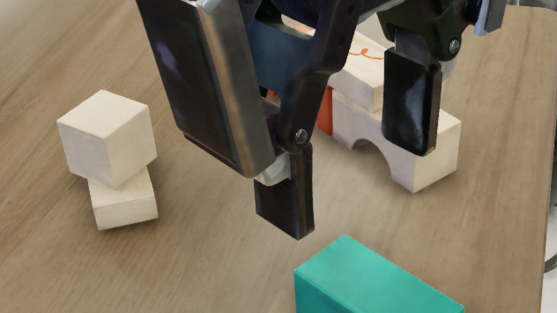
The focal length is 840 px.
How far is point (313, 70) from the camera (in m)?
0.239
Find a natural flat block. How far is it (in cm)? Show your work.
Location: (131, 206)
Opposite edges: (92, 205), (153, 191)
Apparent size = √((153 − 92)² + (205 − 191)²) = 63 px
True size ≈ 2.8 cm
Depth = focal length × true size ÷ apparent size = 840 × 2.8 ÷ 63 = 37.3 cm
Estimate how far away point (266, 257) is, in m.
0.371
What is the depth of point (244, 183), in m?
0.411
